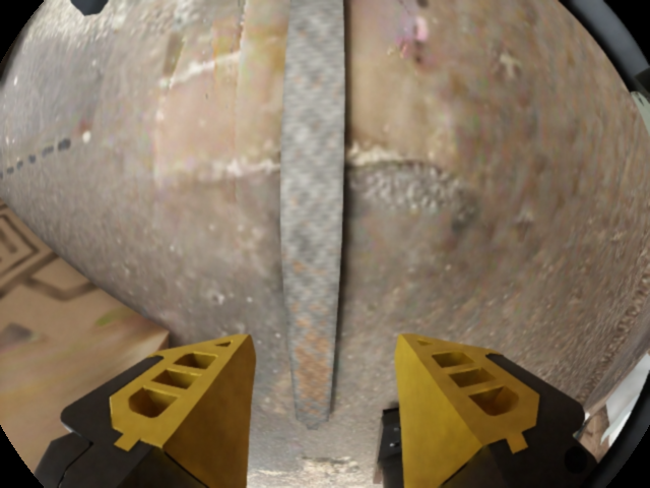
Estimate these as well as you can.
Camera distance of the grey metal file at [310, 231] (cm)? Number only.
10.3
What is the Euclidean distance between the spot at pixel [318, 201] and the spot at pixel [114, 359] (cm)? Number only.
13.7
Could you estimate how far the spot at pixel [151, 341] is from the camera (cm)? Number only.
12.1
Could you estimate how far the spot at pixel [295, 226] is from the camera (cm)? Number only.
10.2
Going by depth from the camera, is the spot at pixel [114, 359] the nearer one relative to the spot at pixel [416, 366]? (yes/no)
no
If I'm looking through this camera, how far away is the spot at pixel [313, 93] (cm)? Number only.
8.2
